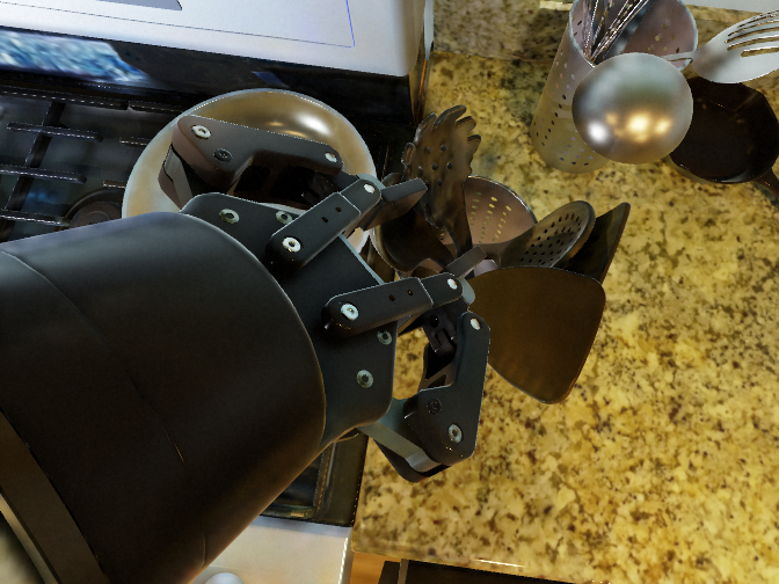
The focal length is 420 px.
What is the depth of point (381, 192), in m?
0.178
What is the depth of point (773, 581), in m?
0.429
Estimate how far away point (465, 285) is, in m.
0.182
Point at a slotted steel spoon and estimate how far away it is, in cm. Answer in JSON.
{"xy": [708, 57], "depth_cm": 32.3}
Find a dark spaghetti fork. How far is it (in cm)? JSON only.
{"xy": [424, 165], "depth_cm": 31.1}
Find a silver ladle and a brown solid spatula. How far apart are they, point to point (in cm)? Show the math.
Silver ladle: pixel (649, 100), depth ≈ 29.8 cm
Brown solid spatula: pixel (531, 319), depth ≈ 24.0 cm
Gap in the image plane ≈ 17.8 cm
Depth gap = 29.8 - 24.0 = 5.8 cm
Total distance = √(gap in the image plane² + depth gap²) = √(17.8² + 5.8²) = 18.7 cm
